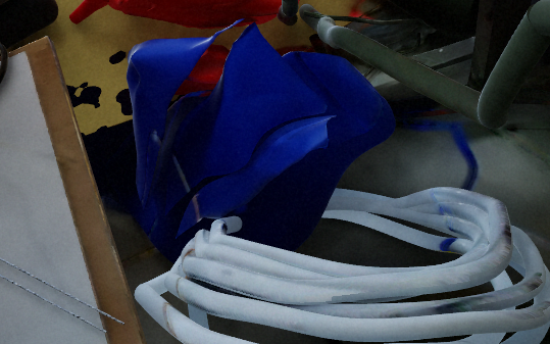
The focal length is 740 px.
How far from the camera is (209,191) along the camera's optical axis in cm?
85.7

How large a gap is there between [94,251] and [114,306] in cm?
5.6

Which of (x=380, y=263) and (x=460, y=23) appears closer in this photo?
(x=380, y=263)

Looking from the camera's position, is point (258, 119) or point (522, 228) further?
point (522, 228)

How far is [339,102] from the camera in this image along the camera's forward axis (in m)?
0.862

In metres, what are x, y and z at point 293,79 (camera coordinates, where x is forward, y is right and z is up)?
(0.828, 0.021, 0.104)

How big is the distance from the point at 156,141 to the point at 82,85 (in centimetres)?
29.6

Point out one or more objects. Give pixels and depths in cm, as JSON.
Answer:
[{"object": "blue flower", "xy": [253, 141], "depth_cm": 81.6}, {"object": "white board", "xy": [11, 153], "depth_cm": 70.5}]

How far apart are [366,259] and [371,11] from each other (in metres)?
0.383

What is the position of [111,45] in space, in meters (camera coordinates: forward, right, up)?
(1.128, -0.249, 0.193)

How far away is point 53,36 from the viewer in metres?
1.153

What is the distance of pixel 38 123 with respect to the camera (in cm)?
71.5

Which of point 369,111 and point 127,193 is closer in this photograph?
point 369,111

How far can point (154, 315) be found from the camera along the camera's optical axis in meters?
0.680

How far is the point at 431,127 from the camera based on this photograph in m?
0.993

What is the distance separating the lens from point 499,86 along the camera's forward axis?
0.499m

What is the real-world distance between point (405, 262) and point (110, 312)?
1.382 feet

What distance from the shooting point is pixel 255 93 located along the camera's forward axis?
32.18 inches
